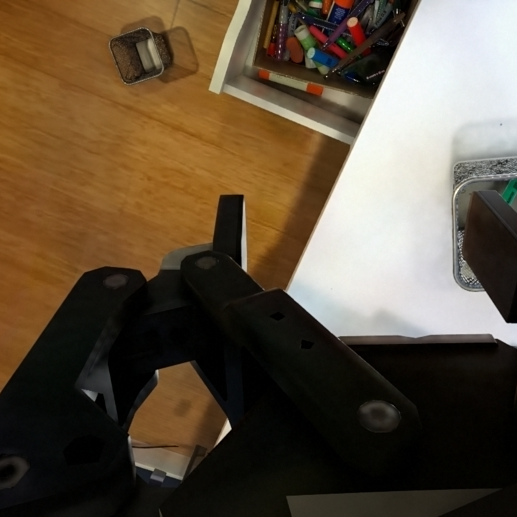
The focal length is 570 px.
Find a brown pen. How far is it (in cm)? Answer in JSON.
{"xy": [383, 30], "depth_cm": 79.3}
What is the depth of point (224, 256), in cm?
12.3
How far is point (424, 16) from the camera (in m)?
0.494
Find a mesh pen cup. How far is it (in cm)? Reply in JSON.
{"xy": [148, 55], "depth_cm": 126.7}
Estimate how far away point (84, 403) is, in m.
0.085
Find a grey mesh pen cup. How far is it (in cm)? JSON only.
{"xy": [495, 176], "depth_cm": 43.1}
